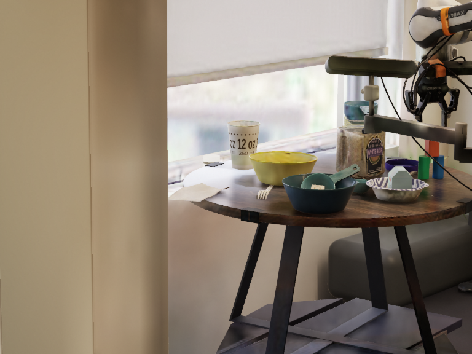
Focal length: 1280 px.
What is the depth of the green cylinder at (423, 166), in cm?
327.7
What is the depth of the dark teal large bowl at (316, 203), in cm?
295.4
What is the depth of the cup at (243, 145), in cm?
338.3
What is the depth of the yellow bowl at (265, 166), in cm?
325.4
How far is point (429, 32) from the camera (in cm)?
311.0
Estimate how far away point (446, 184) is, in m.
3.296
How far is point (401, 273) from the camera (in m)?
4.331
